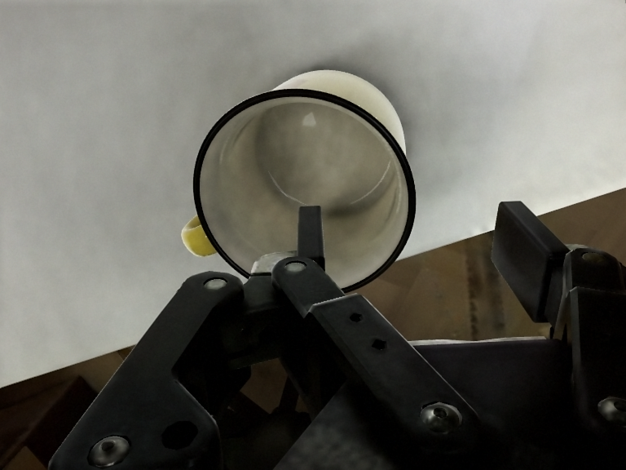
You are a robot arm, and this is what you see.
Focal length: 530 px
Out of the spot at pixel (293, 159) and the spot at pixel (80, 299), the one further from the camera is the spot at pixel (80, 299).
As far as I can tell, the spot at pixel (373, 4) is 265 millimeters from the camera.
The image puts the spot at pixel (96, 295) at a depth of 380 millimeters.
The image puts the spot at pixel (183, 172) at a depth of 325 millimeters.
